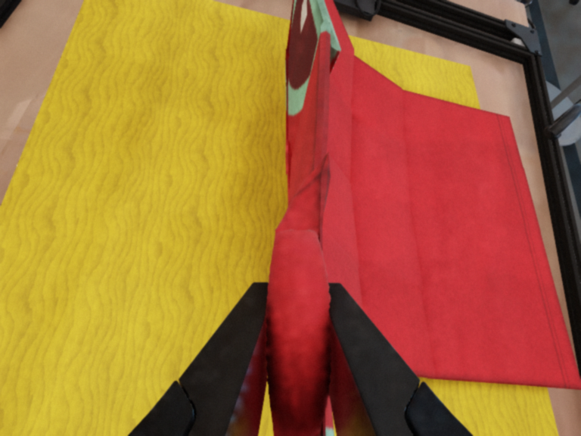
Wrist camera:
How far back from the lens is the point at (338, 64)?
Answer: It's 40.6 centimetres away.
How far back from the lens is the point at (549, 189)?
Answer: It's 60.8 centimetres away.
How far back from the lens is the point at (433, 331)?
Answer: It's 36.8 centimetres away.
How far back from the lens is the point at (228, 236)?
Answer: It's 36.4 centimetres away.
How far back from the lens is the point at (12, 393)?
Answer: It's 27.5 centimetres away.
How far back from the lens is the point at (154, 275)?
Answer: It's 33.3 centimetres away.
